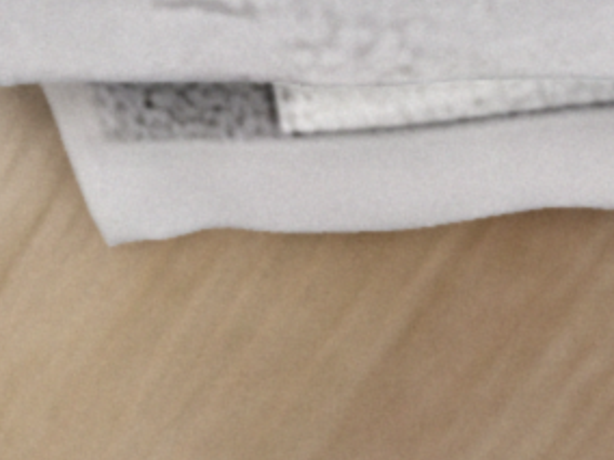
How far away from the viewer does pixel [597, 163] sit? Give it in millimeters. Maybe 174 millimeters.
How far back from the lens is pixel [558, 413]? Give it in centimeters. Looks like 18.8 centimeters.
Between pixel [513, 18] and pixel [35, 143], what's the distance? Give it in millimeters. Straight line: 64 millimeters.
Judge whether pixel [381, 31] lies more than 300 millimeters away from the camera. no
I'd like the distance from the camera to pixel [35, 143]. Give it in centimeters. 18.5 centimeters.
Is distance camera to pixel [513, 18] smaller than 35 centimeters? yes
